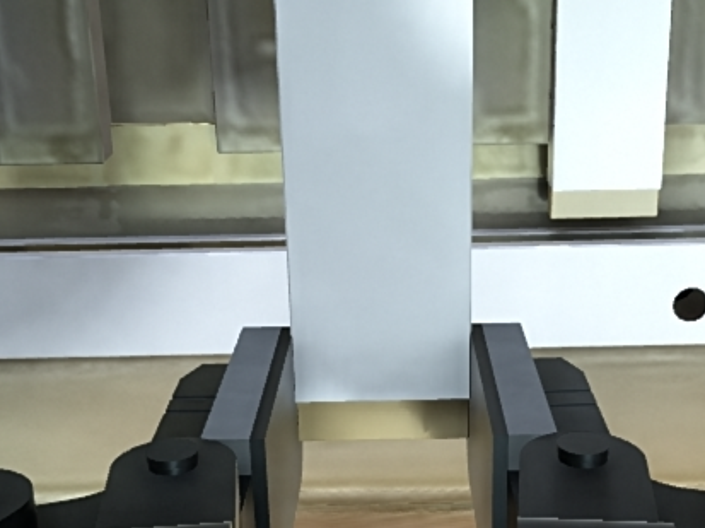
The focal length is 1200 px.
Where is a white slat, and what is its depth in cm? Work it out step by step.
Pixel: (410, 376)
Edge pixels: (280, 131), (472, 131)
Span in pixels = 472 - 280 = 192 px
True span ~ 2.3 cm
Distance from the camera = focal length * true span / span in pixels = 1200 * 2.3 / 192 = 14.4 cm
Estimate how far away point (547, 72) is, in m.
0.24
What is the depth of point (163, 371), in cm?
26.4
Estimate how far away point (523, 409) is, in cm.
12.8
